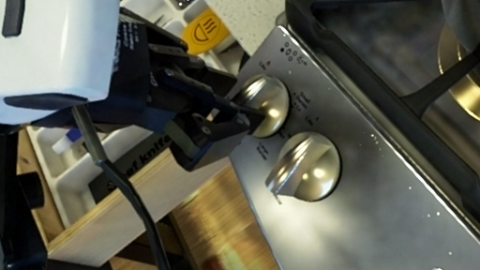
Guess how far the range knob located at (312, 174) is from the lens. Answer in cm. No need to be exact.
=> 34
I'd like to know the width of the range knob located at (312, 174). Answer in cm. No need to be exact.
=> 5
